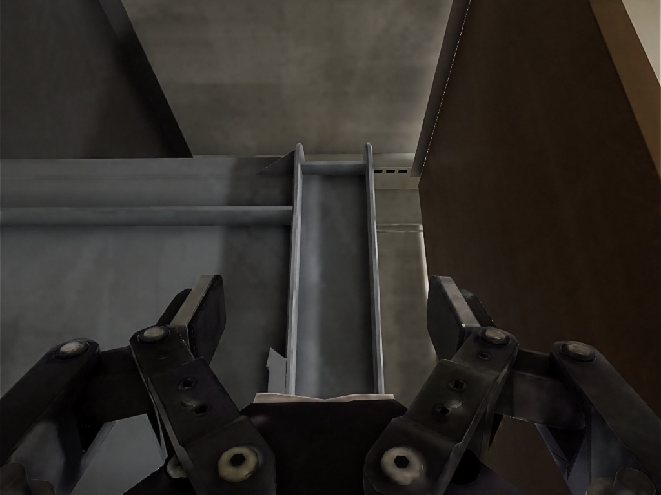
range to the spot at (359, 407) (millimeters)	95
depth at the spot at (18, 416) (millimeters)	89
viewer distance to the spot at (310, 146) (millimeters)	888
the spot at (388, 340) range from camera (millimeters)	822
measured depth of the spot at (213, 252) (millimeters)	250
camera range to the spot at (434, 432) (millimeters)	78
